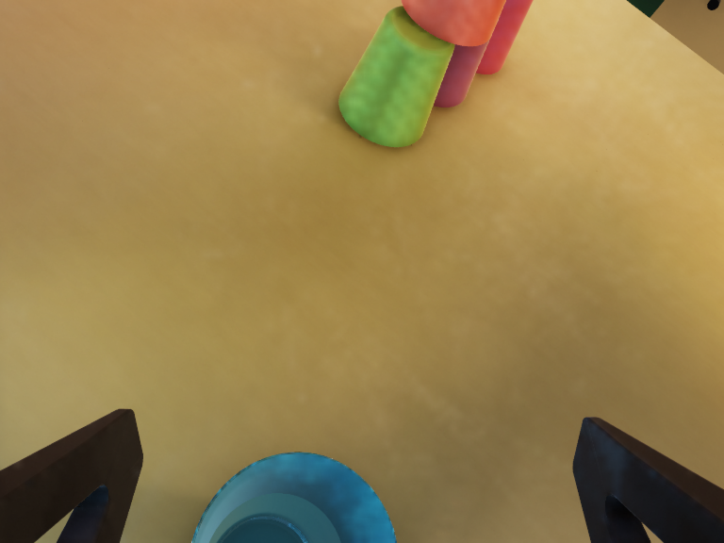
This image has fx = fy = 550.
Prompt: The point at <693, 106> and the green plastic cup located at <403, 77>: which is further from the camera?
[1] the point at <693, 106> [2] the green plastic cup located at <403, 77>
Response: [1]

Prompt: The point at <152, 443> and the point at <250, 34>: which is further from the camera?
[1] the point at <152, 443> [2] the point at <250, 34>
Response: [2]

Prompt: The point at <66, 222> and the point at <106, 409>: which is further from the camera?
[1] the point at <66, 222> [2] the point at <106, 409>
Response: [1]

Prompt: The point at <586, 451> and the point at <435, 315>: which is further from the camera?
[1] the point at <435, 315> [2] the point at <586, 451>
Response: [1]

